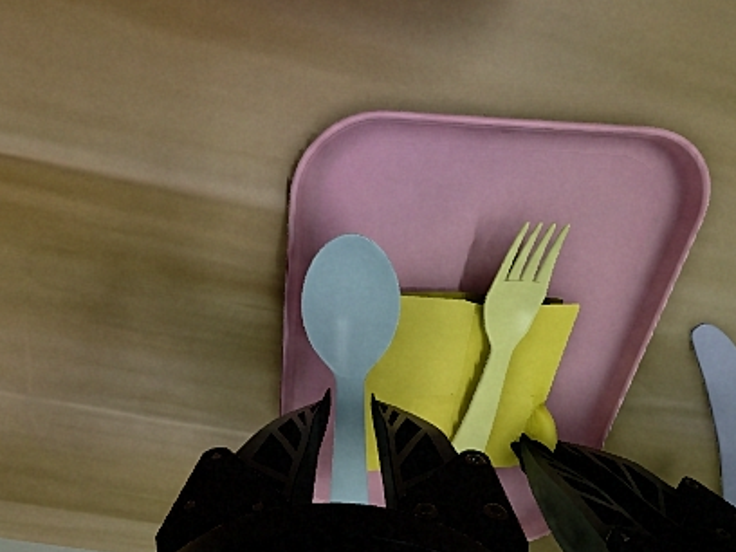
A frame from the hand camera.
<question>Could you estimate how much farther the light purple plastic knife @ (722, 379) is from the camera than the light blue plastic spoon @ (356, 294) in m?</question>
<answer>0.087 metres.</answer>
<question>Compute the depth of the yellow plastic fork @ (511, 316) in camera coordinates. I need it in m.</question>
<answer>0.198 metres.</answer>
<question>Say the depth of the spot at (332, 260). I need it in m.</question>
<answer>0.146 metres.</answer>
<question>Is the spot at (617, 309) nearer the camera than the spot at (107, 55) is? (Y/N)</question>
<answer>N.</answer>
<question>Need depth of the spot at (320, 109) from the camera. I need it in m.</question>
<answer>0.184 metres.</answer>
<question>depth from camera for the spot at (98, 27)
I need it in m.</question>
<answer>0.169 metres.</answer>
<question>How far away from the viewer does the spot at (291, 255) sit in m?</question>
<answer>0.192 metres.</answer>
